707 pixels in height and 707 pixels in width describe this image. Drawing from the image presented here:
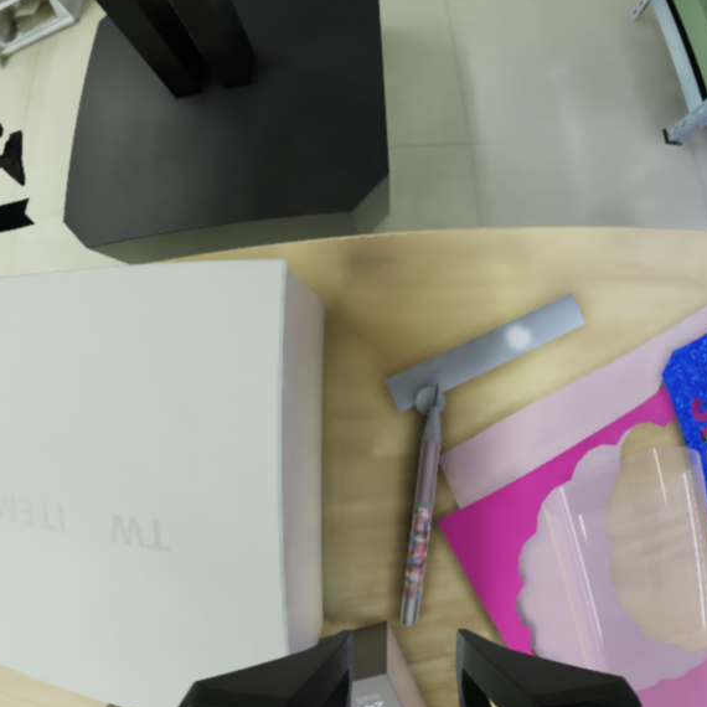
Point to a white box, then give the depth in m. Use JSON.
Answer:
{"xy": [128, 552], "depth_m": 0.161}

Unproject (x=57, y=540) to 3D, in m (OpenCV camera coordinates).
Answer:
(-0.124, 0.074, 0.164)

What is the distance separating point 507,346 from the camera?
25.2 centimetres

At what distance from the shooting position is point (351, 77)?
2.430 ft

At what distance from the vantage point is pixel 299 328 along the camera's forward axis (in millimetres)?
194

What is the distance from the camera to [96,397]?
6.44 inches

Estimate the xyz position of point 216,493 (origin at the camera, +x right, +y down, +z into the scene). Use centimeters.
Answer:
(-4.8, 4.8, 15.9)

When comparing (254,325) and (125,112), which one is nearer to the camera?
(254,325)

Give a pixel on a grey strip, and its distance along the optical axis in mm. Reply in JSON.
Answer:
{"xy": [521, 336], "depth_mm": 252}

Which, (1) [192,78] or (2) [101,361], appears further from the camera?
(1) [192,78]

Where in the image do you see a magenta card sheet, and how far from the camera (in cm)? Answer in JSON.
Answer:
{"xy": [498, 542], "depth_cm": 24.7}

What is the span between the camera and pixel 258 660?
0.16 meters

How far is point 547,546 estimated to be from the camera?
0.810 feet

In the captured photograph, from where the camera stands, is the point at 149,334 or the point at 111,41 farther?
the point at 111,41

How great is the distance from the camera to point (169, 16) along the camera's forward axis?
0.60m

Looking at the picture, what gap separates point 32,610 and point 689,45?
1419mm

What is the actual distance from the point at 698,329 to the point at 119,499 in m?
0.32

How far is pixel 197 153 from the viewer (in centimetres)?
75.9

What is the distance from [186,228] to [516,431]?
67.2 centimetres

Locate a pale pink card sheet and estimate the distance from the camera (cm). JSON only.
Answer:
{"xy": [479, 478], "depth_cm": 25.2}

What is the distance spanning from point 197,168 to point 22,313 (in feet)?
2.21
